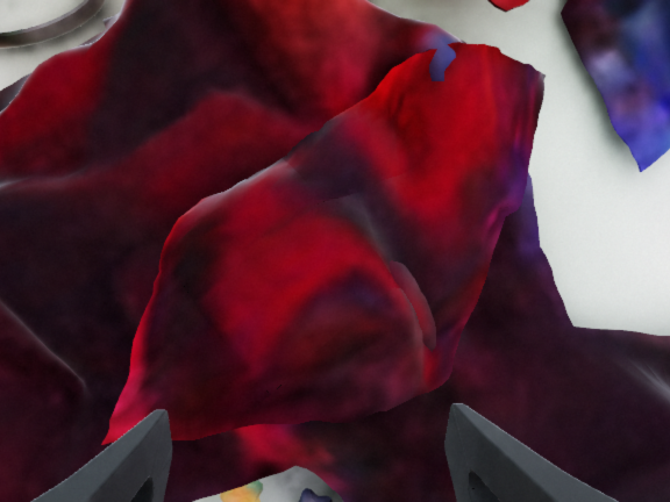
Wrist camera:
How far to the left or right of where the gripper is pointing is the dark scissors?
Options: left 12 centimeters | right 12 centimeters
Answer:
left 12 centimeters
Tell me how far the end effector's fingertips are from the spot at x=223, y=47.
Options: 68 centimeters | 35 centimeters | 18 centimeters | 130 centimeters
Answer:
18 centimeters
How would the gripper need to translate, in its own coordinates, for its tips to touch the spot at x=115, y=58?
Options: left 9 centimeters / down 9 centimeters / forward 14 centimeters | left 9 centimeters / up 9 centimeters / forward 14 centimeters | right 9 centimeters / down 9 centimeters / forward 14 centimeters | right 9 centimeters / up 9 centimeters / forward 14 centimeters
Answer:
left 9 centimeters / up 9 centimeters / forward 14 centimeters
Please report the up or down distance, in the wrist camera image, between the gripper's pointing line and the dark scissors.
Options: up 11 centimeters | down 11 centimeters
Answer:
up 11 centimeters
To center the spot at x=280, y=212 on the gripper's axis, what sideways and vertical motion is required?
Options: left 1 centimeter / up 3 centimeters | left 1 centimeter / down 3 centimeters
Answer:
left 1 centimeter / up 3 centimeters
